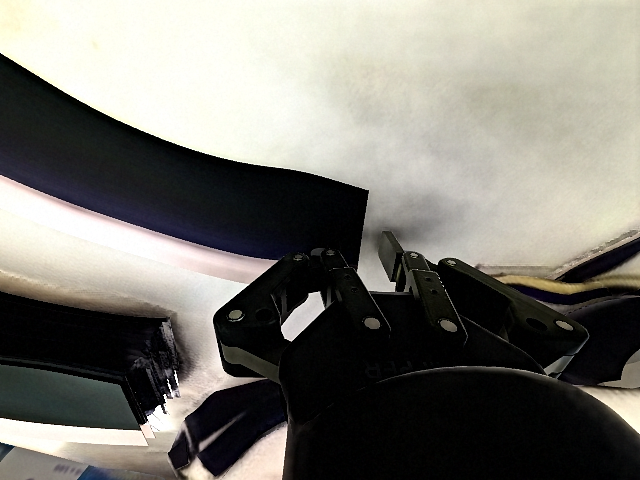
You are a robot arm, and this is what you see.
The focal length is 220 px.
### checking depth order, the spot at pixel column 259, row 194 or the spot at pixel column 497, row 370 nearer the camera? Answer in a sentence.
The spot at pixel column 497, row 370 is closer to the camera.

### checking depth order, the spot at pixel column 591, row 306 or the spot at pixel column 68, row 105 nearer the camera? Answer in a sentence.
The spot at pixel column 68, row 105 is closer to the camera.

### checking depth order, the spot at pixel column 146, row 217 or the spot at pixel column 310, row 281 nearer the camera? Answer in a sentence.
The spot at pixel column 310, row 281 is closer to the camera.

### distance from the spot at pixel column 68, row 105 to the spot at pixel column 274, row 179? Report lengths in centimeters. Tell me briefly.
Roughly 12.7 centimetres.

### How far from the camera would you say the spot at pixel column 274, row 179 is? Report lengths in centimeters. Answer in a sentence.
I'd say 15.1 centimetres.

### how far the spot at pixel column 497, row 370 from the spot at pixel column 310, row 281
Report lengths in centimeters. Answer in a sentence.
It's about 9.0 centimetres.

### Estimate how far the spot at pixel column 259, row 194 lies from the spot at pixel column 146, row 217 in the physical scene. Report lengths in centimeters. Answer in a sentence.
The distance is about 8.6 centimetres.

